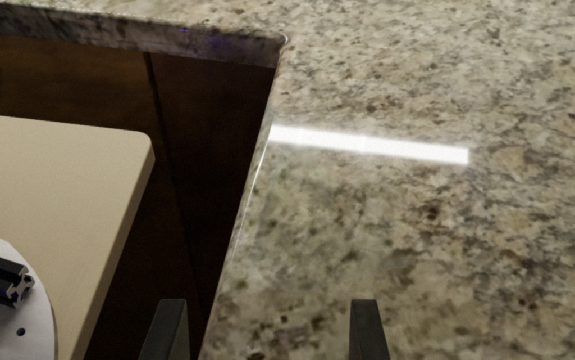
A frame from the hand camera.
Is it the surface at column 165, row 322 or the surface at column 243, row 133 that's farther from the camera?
The surface at column 243, row 133.
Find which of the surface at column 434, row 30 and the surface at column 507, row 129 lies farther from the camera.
The surface at column 434, row 30.
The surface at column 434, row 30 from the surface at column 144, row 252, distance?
Approx. 48.8 centimetres.
